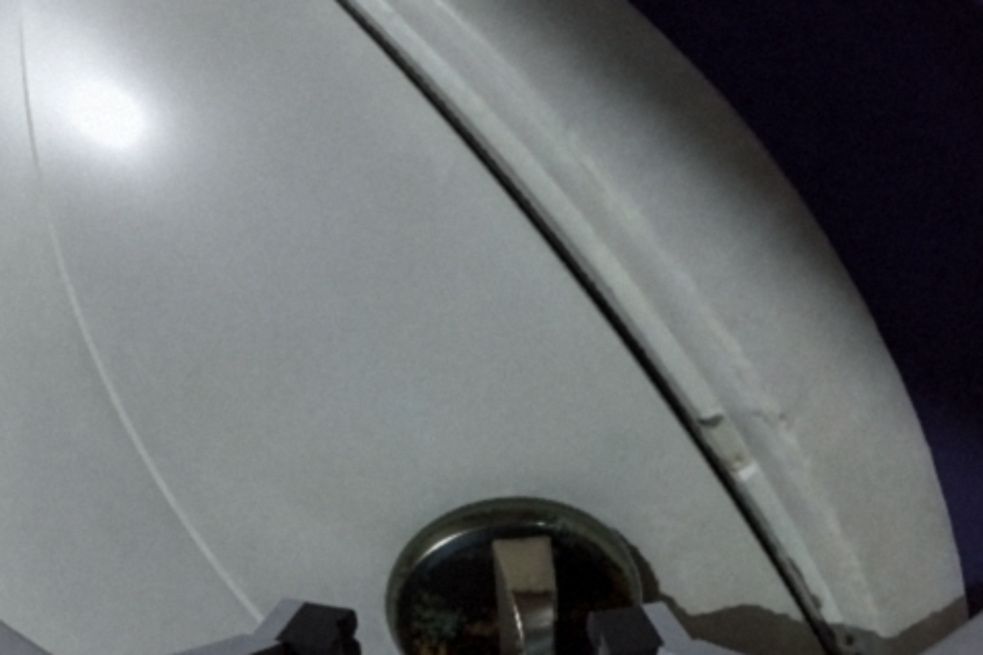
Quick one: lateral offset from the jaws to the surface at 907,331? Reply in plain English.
The side-to-side move that centers the gripper on the surface at 907,331 is 13.0 centimetres to the right.
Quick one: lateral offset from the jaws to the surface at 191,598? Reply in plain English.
The side-to-side move that centers the gripper on the surface at 191,598 is 9.9 centimetres to the left.
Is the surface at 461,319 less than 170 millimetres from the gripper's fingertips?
yes
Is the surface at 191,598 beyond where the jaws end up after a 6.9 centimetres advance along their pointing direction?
no
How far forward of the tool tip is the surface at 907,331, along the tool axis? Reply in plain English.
The approach-axis offset between the TCP and the surface at 907,331 is 1.8 centimetres.
